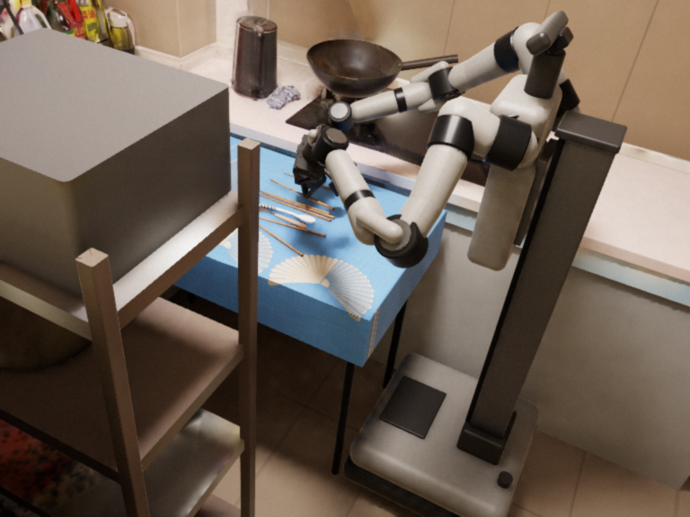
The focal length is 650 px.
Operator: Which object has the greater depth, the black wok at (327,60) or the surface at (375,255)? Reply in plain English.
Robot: The black wok at (327,60) is farther.
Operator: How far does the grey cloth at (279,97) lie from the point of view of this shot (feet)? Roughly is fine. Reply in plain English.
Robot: I'd estimate 7 feet.
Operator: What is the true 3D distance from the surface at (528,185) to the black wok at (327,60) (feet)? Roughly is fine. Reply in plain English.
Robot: roughly 4 feet
